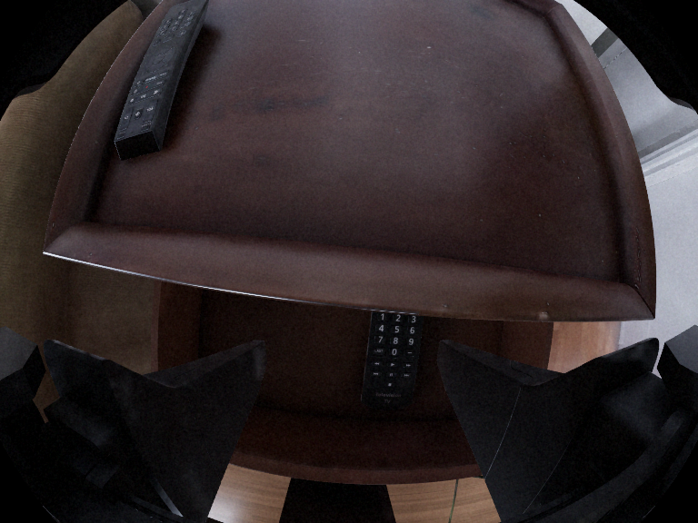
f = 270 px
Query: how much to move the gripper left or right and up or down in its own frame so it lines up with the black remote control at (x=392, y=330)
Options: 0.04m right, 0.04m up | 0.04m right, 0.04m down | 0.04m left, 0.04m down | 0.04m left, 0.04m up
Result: 0.04m right, 0.04m down
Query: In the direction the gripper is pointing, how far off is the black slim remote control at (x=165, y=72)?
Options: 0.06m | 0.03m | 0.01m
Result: 0.06m
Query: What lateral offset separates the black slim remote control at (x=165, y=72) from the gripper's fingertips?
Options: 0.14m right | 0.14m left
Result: 0.14m left
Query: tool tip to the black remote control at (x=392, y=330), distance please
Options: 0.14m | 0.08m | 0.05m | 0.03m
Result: 0.14m
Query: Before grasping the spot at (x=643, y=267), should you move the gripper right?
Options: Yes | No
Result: Yes
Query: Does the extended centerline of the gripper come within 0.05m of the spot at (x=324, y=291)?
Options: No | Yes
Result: Yes
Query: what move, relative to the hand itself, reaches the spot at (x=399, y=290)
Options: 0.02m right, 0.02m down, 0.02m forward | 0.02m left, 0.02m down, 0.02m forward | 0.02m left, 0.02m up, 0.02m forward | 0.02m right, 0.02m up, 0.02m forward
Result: 0.02m right, 0.02m up, 0.02m forward
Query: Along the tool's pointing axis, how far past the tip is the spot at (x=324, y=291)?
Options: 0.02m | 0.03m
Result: 0.02m
